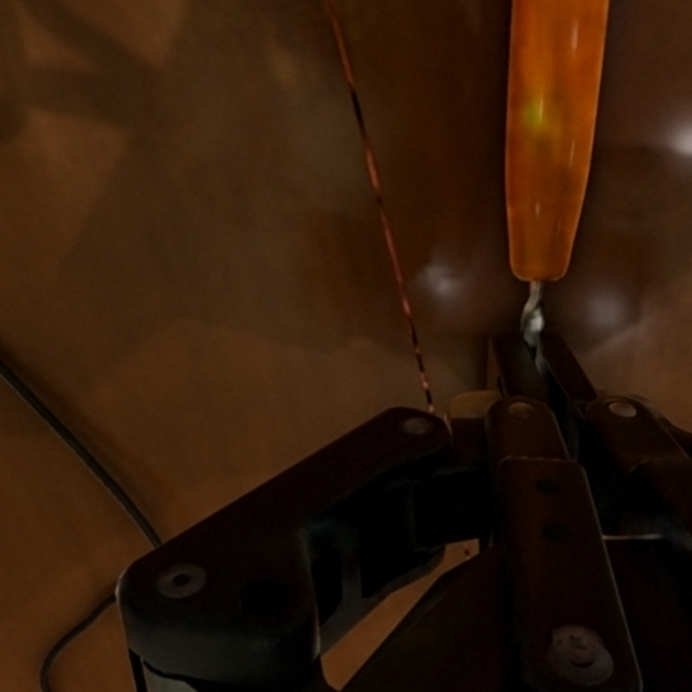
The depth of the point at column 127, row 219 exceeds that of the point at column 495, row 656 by 3.5 inches.
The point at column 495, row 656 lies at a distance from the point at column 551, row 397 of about 2.9 inches.
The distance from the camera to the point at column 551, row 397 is 5.6 inches.
